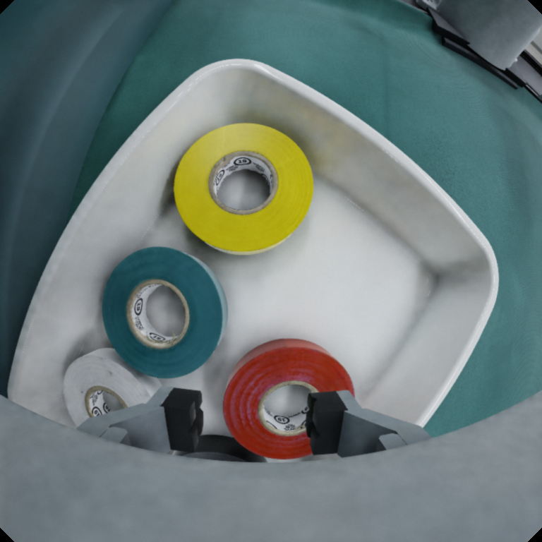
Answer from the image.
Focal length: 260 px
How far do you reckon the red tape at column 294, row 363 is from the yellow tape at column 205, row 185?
around 104 mm
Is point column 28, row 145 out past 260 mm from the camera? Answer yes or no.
no
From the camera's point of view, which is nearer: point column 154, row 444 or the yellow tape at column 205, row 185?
point column 154, row 444
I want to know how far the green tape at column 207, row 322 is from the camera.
around 125 mm
